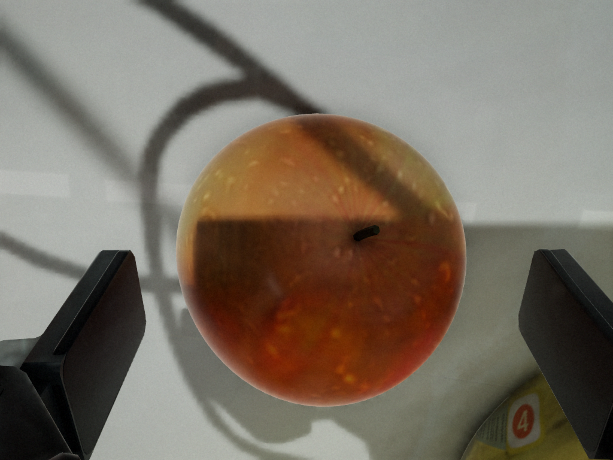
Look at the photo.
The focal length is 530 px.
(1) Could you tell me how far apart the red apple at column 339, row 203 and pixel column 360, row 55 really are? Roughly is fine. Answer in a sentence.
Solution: The distance is about 5 cm.
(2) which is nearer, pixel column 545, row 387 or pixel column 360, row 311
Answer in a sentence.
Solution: The closer one is pixel column 360, row 311.
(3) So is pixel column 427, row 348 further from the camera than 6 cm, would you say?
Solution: Yes
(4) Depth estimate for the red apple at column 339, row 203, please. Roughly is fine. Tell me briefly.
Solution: Estimated at 11 cm.
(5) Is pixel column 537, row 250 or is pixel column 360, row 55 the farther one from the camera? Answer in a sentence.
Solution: That's pixel column 360, row 55.
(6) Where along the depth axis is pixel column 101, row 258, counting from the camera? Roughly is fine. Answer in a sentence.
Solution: The depth is 11 cm.
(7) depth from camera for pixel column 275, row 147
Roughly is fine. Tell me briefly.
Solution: 11 cm, roughly.
